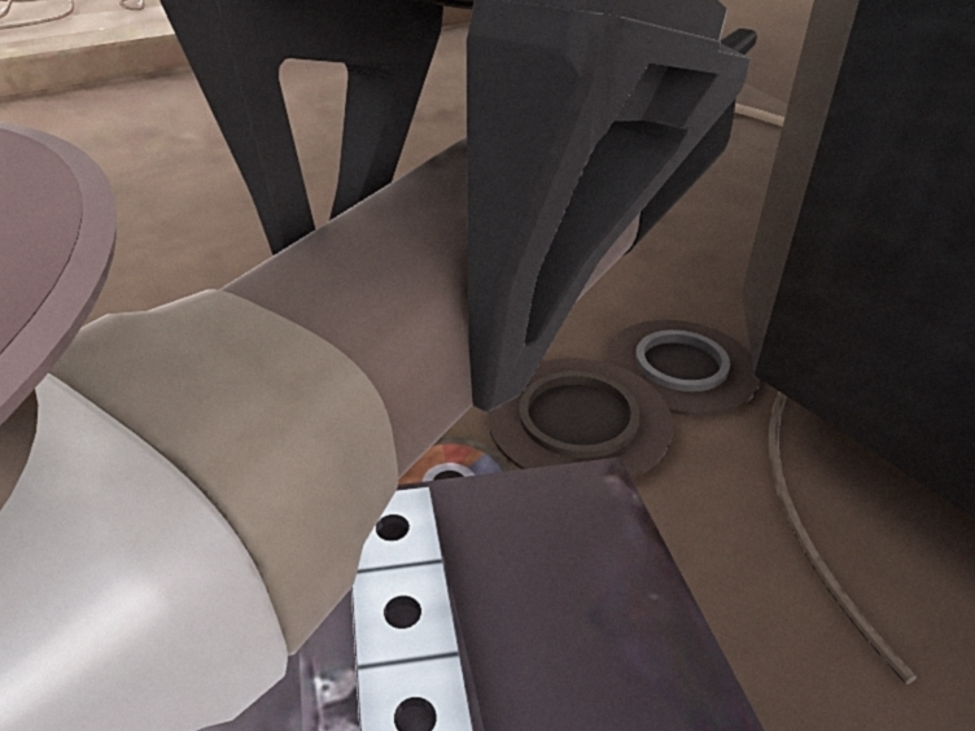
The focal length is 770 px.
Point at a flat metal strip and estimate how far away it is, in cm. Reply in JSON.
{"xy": [392, 572], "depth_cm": 24.4}
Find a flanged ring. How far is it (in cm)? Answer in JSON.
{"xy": [665, 348], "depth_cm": 51.4}
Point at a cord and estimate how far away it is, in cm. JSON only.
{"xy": [887, 652], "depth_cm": 33.0}
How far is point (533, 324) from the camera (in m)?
0.153
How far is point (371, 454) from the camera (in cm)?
12.5
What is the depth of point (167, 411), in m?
0.110
